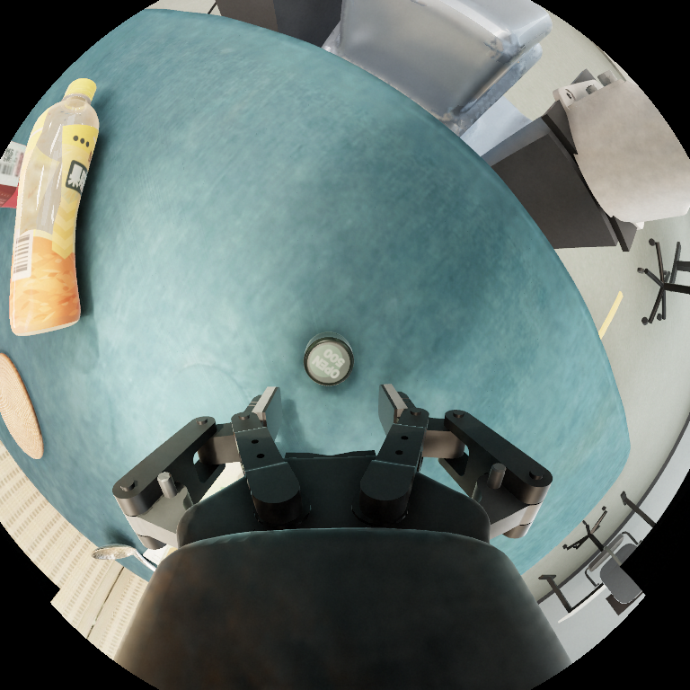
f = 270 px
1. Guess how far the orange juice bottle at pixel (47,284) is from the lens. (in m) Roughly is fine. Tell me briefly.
The camera is separated from the orange juice bottle at pixel (47,284) by 0.10 m.
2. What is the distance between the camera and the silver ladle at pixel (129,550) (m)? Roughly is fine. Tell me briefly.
The depth of the silver ladle at pixel (129,550) is 0.21 m.
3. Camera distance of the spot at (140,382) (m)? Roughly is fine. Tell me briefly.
The spot at (140,382) sits 0.17 m from the camera.
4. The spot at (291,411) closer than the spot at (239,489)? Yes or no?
no
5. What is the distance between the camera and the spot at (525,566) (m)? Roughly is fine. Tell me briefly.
The spot at (525,566) lies at roughly 0.29 m from the camera.
